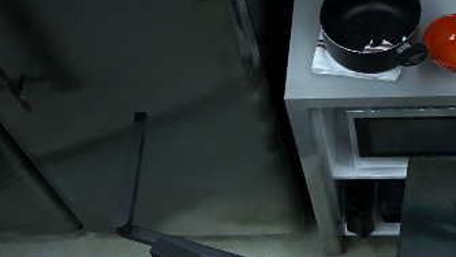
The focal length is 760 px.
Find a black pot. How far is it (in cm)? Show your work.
Position in the image: (380, 10)
Opposite edges: (319, 21), (421, 14)
Apparent size = sqrt((421 - 319)^2 + (21 - 14)^2) = 102 px
Physical size: about 24.9 cm
Depth = focal length * physical size / apparent size = 760 * 24.9 / 102 = 185.5 cm
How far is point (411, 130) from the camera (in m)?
1.981
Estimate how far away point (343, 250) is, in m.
2.561
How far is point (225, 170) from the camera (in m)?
2.199
